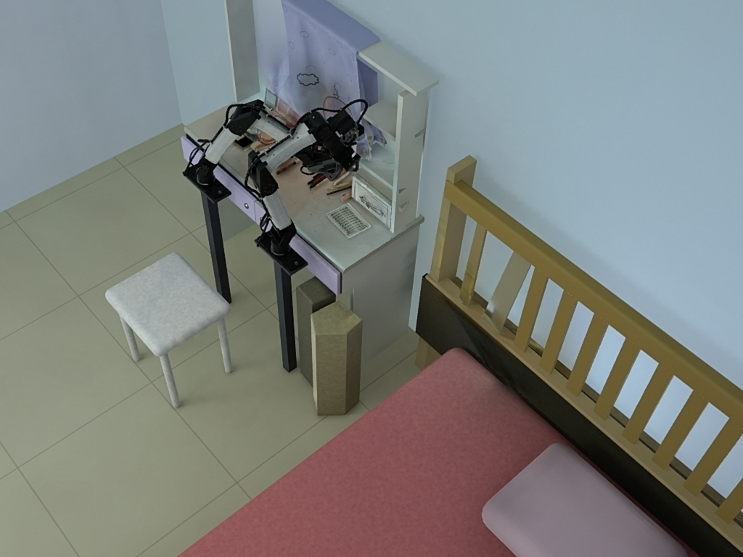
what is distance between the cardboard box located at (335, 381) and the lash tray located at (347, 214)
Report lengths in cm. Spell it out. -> Sixty-five centimetres.
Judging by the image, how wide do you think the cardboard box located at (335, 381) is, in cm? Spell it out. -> Nineteen centimetres.
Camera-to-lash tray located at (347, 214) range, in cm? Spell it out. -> Three hundred nineteen centimetres.
